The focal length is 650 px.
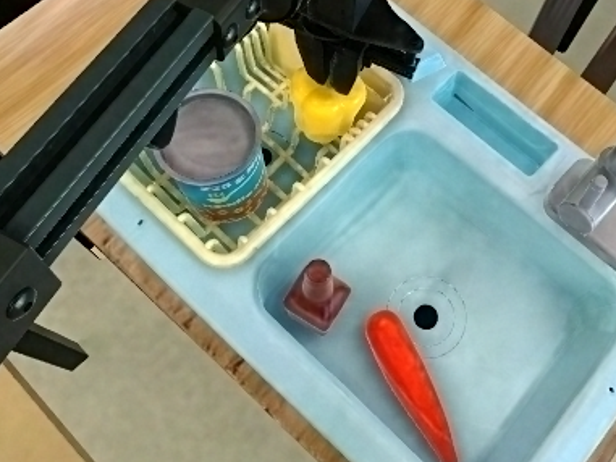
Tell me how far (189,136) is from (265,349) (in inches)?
5.51

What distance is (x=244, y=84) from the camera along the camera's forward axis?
525 millimetres

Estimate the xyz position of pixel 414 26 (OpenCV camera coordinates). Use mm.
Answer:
(81, -156, 482)

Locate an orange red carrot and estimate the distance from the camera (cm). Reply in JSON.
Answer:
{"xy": [382, 336], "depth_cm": 44.1}

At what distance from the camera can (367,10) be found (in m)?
0.35

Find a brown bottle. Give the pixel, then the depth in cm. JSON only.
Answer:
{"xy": [324, 288], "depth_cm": 38.6}

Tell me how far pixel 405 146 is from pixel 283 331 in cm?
16.3

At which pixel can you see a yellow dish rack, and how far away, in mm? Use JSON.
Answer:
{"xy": [275, 44], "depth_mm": 491}

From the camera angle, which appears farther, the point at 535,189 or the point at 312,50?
the point at 535,189

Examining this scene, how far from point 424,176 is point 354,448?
208 mm

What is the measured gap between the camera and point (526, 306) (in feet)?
1.56

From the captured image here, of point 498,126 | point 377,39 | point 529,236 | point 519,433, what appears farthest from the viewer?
point 498,126

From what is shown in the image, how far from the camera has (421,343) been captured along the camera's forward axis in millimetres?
469

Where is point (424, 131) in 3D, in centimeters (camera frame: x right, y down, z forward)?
(8.3, -7.1, 45.7)

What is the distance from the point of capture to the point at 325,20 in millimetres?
348

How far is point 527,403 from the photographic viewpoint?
17.48 inches

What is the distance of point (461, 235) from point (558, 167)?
90 millimetres

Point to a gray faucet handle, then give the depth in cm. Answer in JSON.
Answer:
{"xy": [576, 217], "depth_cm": 38.7}

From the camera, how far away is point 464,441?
0.45 m

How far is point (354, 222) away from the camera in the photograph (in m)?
0.49

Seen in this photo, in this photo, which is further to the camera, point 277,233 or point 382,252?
point 382,252
